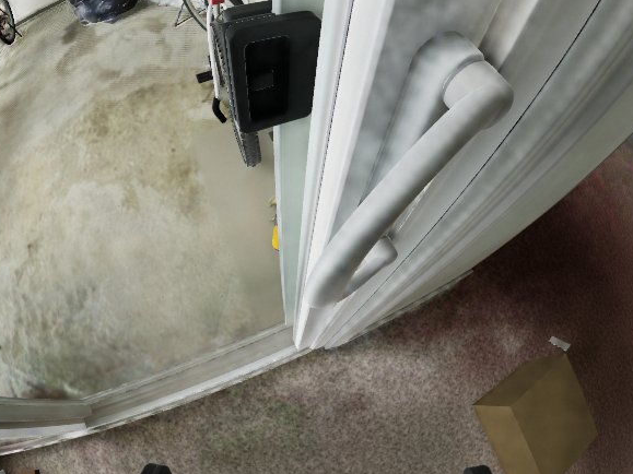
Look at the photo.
Measured only along the gripper's pointing direction, how far away from the fingertips is the spot at pixel 401,97?
5.6 centimetres.
I need the approach-axis distance from the fingertips to the spot at pixel 517,156.
9.4 centimetres.
Is the spot at pixel 454,173 less than 30 centimetres away from the gripper tips or not? Return a boolean.
True
Camera view: the spot at pixel 401,97 left or right of the gripper?
Right.
My camera shows the spot at pixel 517,156; should I move up or down in this frame to point straight at it?
Up.
